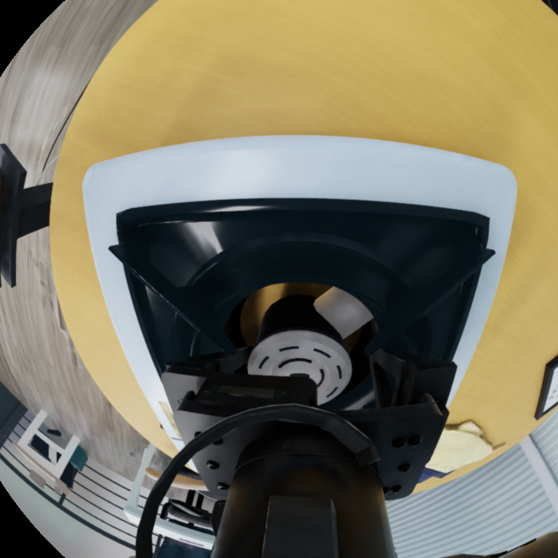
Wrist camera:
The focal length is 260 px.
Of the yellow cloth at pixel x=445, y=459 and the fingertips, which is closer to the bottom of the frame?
The yellow cloth at pixel x=445, y=459

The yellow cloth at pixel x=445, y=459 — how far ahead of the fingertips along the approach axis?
103 millimeters

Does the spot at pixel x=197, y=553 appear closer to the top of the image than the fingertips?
Nope

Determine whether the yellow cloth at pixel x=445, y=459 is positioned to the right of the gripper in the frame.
Yep

